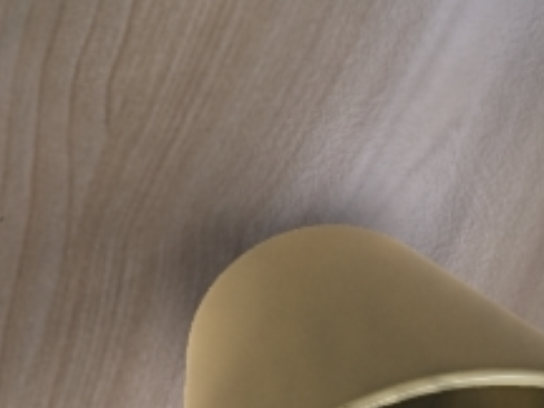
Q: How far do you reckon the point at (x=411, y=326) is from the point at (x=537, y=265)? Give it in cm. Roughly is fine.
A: 14 centimeters
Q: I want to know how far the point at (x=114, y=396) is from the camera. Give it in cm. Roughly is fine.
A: 25 centimeters
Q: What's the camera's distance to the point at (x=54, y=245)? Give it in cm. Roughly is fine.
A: 24 centimeters
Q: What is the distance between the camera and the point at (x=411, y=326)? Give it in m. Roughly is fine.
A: 0.13 meters
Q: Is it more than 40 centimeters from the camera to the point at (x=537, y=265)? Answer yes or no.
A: no
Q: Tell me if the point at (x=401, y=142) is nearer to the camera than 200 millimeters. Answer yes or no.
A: no
